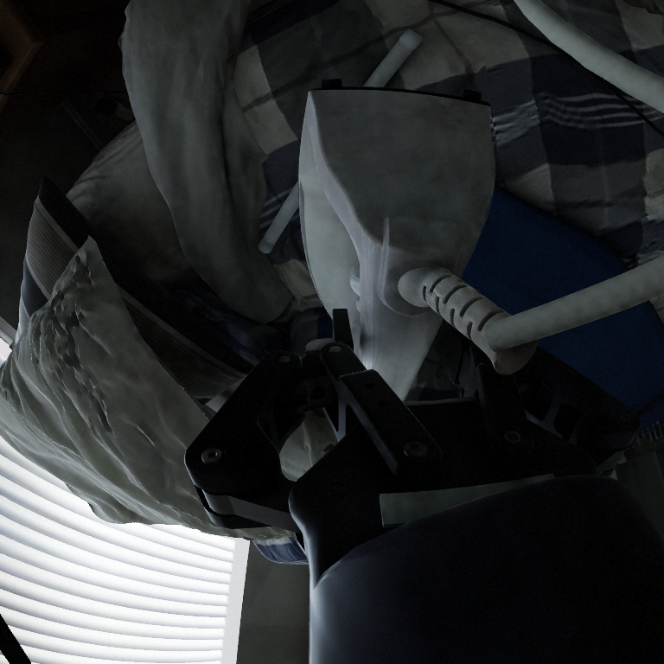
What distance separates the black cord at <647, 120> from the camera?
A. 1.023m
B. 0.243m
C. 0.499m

B. 0.243m

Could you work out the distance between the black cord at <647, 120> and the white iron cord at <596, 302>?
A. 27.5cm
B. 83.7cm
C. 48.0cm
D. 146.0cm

C. 48.0cm

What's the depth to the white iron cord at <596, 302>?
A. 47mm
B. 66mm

A. 47mm

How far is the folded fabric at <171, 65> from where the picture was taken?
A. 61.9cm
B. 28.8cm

B. 28.8cm

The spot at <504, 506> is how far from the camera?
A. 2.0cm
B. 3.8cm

B. 3.8cm

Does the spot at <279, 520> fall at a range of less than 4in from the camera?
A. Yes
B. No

A. Yes

